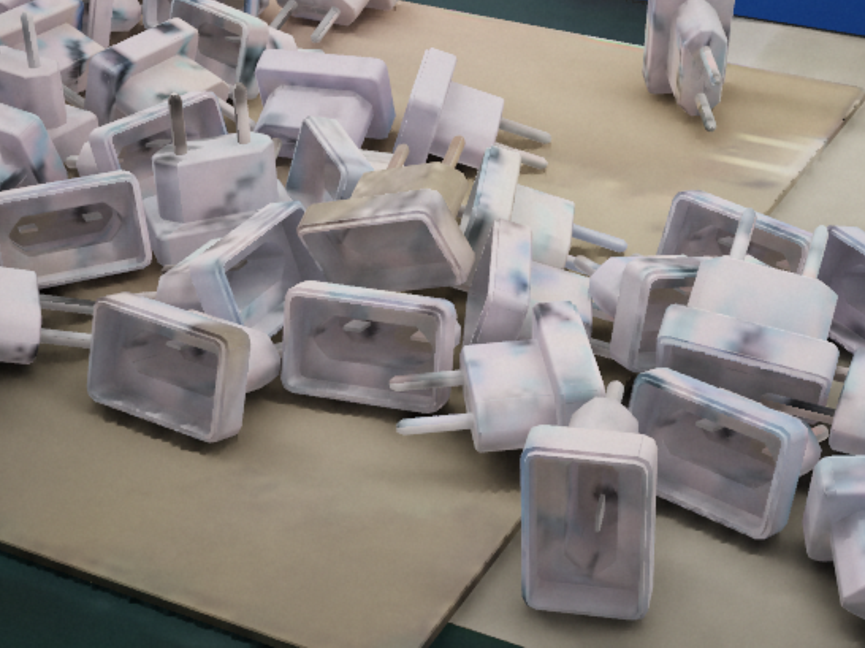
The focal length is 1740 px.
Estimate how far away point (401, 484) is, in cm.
42.1
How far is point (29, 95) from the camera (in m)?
0.559
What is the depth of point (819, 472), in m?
0.384
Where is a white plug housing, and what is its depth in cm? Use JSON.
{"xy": [103, 222], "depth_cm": 52.3}
